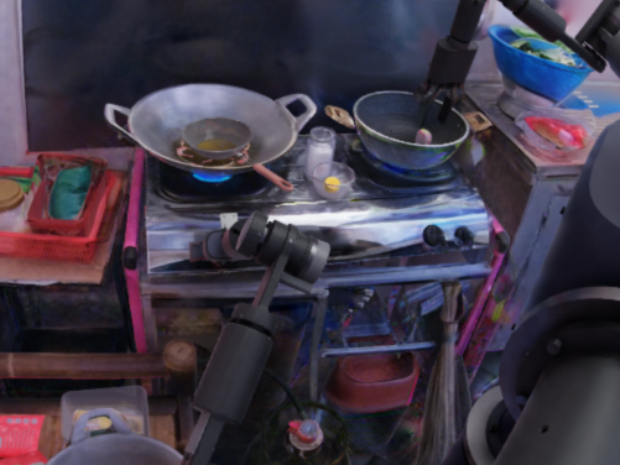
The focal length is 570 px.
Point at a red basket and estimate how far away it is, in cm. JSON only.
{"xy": [79, 255], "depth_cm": 107.0}
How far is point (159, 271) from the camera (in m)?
1.016
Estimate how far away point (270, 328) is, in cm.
61.3
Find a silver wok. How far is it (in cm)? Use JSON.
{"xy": [275, 123], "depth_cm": 120.1}
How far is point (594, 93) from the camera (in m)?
1.404
